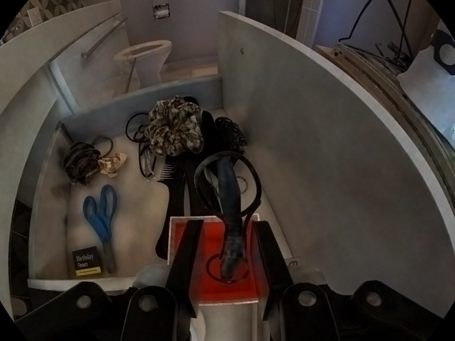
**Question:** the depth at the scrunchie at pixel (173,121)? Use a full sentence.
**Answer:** The range from the camera to the scrunchie at pixel (173,121) is 25.2 centimeters.

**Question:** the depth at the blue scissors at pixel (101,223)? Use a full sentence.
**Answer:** The range from the camera to the blue scissors at pixel (101,223) is 20.5 centimeters.

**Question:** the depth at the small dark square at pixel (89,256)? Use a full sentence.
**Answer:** The range from the camera to the small dark square at pixel (89,256) is 17.7 centimeters.

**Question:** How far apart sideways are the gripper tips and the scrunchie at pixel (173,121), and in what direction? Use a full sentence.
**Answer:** Compared with the fingertips, the scrunchie at pixel (173,121) sits off to the side by 8.1 centimeters left.

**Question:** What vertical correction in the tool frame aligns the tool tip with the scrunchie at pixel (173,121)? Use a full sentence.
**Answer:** From the hand camera's perspective, the scrunchie at pixel (173,121) is offset from the gripper centerline by 4.7 centimeters up.

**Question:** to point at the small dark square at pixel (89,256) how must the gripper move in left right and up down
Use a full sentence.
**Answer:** To aim the arm at the small dark square at pixel (89,256), jog it 18.9 centimeters left and 11.3 centimeters down.

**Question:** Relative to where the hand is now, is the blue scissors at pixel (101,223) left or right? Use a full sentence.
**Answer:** To grasp the blue scissors at pixel (101,223), the jaws have to slide left.

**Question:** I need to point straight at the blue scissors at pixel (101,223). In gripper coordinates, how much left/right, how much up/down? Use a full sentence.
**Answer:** To center the blue scissors at pixel (101,223) on the tool axis, the gripper moves 17.9 centimeters left and 8.0 centimeters down.

